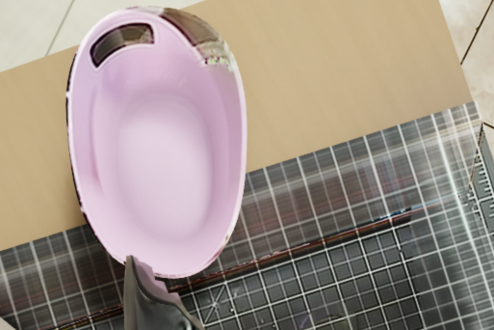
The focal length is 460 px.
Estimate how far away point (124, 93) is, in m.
0.32
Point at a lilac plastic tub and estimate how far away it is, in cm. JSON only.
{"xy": [186, 192], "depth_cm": 32.9}
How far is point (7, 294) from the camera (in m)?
0.33
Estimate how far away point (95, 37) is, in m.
0.26
